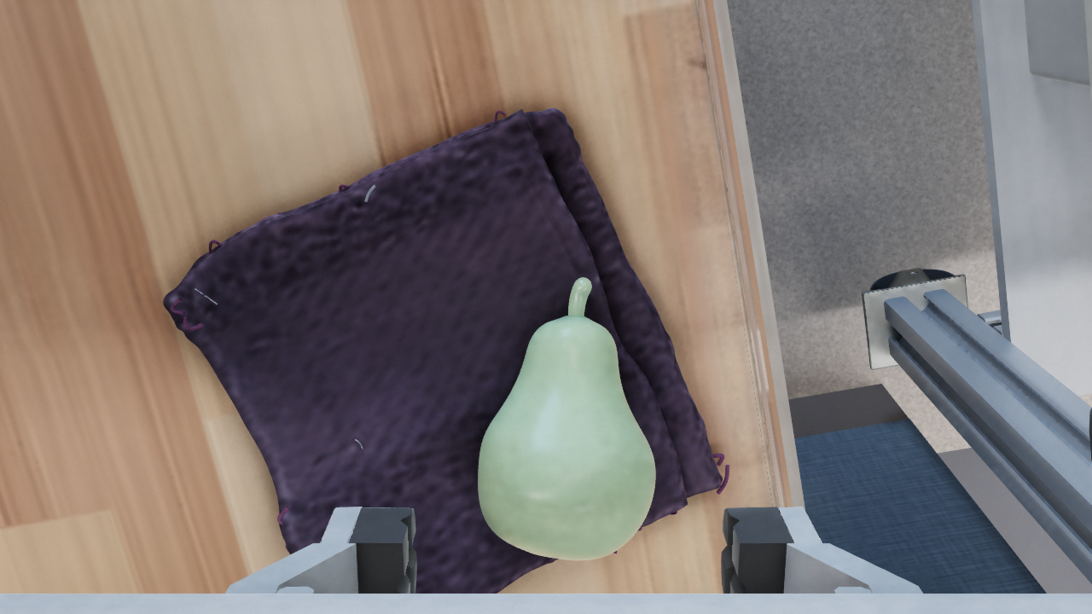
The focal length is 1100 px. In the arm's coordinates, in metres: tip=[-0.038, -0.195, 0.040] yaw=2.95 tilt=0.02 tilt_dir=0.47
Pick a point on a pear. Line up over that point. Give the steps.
Pear: pixel (583, 443)
Going straight down, the gripper lands at: (568, 517)
Gap right in the image ~ 0.003 m
Gap up in the image ~ 0.013 m
Image right, in the arm's axes = (cos(yaw), sin(yaw)) = (cos(2.95), sin(2.95)) = (-0.982, 0.190)
Image up, in the arm's axes = (-sin(yaw), cos(yaw)) = (-0.190, -0.982)
Move = gap right * image right + gap up * image up = 0.003 * (-0.982, 0.190) + 0.013 * (-0.190, -0.982) = (-0.005, -0.012) m
Target = tip + move = (-0.038, -0.195) + (-0.005, -0.012) = (-0.043, -0.207) m
Distance to move = sqrt((-0.005)**2 + (-0.012)**2) = 0.013 m
Lined up already (within 0.02 m)? 0.013 < 0.02, so yes
